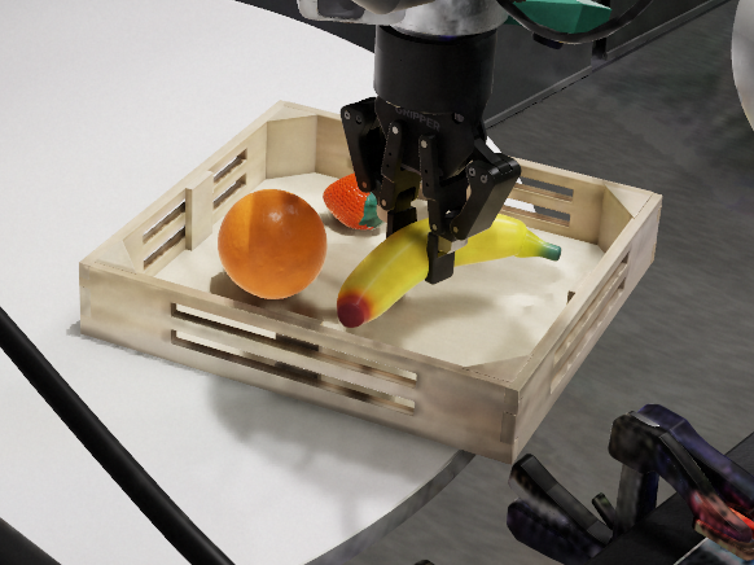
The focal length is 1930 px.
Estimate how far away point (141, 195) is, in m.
1.42
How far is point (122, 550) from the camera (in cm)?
105.9
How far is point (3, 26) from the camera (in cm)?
167.4
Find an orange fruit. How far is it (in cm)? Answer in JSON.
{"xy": [276, 250], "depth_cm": 124.4}
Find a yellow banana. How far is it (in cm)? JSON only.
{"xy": [408, 265], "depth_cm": 122.8}
